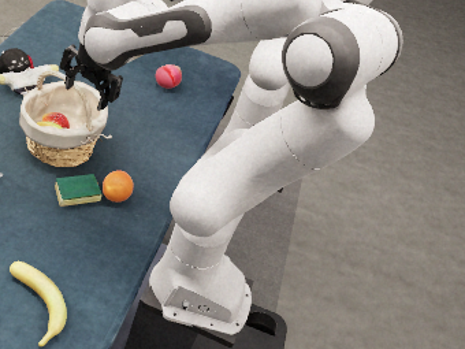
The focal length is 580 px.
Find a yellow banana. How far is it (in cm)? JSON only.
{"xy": [44, 288], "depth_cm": 115.5}
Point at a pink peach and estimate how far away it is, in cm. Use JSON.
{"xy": [164, 80], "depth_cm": 173.0}
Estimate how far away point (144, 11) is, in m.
1.009
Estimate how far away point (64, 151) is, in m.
1.392
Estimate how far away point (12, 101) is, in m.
1.596
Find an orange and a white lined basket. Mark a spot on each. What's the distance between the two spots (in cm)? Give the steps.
Orange: at (115, 190), depth ≈ 135.3 cm
White lined basket: at (73, 107), depth ≈ 153.1 cm
Difference across the image ≈ 24.5 cm
Depth difference = 153.1 - 135.3 = 17.8 cm
Straight-line distance = √(difference across the image² + depth difference²) = √(24.5² + 17.8²) = 30.3 cm
